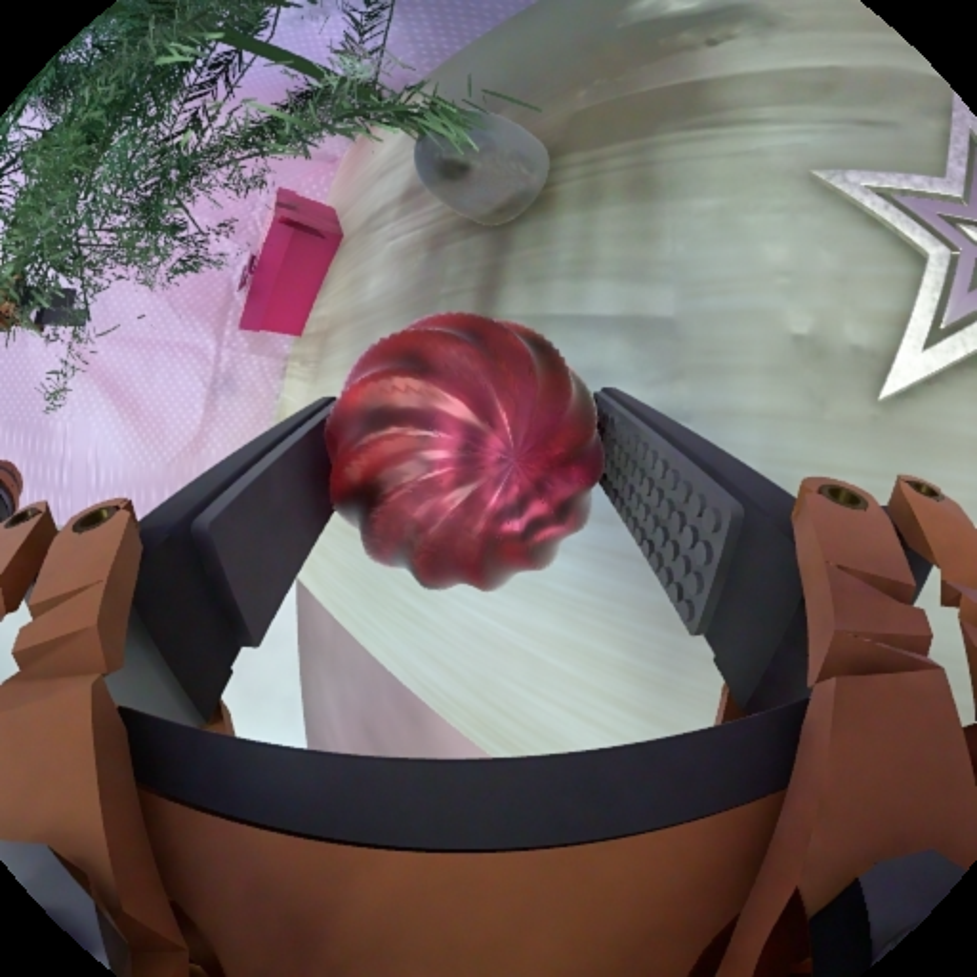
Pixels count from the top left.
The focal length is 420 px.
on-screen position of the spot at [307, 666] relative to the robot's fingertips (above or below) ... Below.
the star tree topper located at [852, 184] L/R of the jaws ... Right.
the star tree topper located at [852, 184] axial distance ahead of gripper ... 0.012 metres.
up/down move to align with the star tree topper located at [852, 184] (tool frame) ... Up: 0.096 metres.
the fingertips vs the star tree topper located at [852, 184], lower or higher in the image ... Lower.
